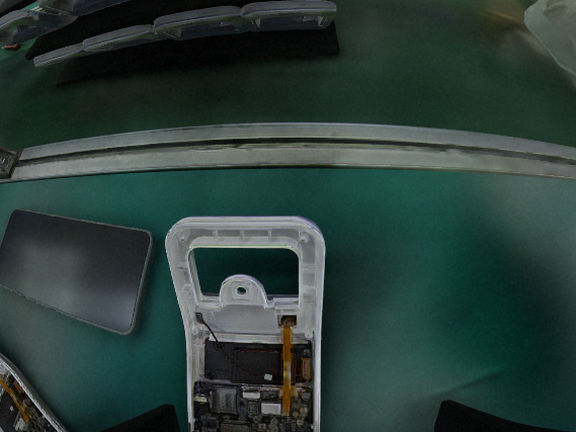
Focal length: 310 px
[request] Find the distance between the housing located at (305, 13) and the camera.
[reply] About 200 mm
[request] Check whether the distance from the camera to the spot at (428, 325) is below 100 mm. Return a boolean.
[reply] False
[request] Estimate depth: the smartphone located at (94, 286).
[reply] About 176 mm
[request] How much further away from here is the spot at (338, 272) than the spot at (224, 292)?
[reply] About 49 mm
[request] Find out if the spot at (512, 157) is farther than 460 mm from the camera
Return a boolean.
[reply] False
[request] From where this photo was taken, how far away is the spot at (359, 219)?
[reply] About 200 mm
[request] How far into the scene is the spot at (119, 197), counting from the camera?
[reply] About 213 mm
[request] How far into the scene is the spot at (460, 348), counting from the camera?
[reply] About 162 mm
